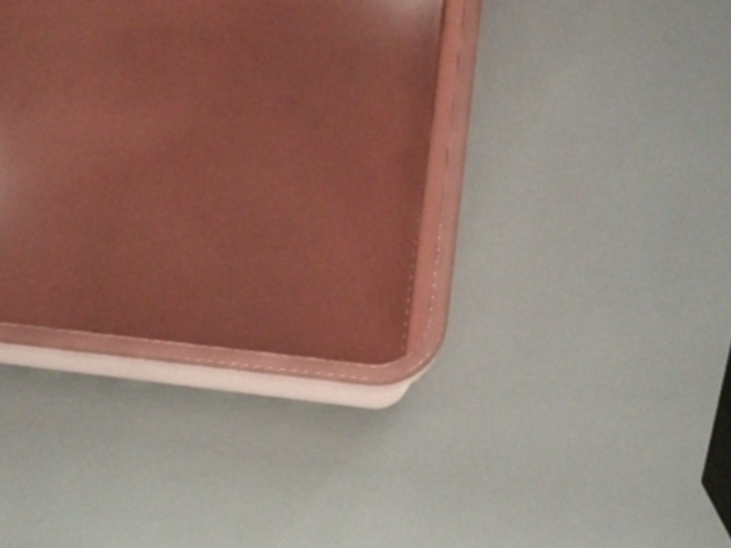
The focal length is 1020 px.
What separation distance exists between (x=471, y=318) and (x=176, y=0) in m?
0.124

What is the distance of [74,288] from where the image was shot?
0.271 metres

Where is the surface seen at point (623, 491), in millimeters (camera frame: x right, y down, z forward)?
(63, 53, 252)

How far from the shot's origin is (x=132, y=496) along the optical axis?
0.848 feet

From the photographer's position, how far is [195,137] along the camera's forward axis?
280 mm

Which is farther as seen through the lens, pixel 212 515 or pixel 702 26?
pixel 702 26

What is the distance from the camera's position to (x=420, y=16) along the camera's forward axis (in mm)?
285

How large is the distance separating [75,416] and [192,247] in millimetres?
54

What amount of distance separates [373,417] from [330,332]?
0.024 m

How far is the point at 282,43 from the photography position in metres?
0.286

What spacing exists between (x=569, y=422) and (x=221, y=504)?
90 mm

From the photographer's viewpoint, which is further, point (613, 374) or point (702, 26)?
point (702, 26)

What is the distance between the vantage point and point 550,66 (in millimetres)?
282

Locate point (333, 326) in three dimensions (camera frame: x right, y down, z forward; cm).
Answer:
(-0.8, 1.4, 26.4)

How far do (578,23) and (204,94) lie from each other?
10.6 centimetres

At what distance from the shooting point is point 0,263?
274 mm

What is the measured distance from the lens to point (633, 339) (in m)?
0.262

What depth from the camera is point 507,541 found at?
0.251 m

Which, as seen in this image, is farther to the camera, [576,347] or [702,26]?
[702,26]

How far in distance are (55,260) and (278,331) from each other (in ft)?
0.211

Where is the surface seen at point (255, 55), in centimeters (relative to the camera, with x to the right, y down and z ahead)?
(-3.1, -6.1, 28.5)
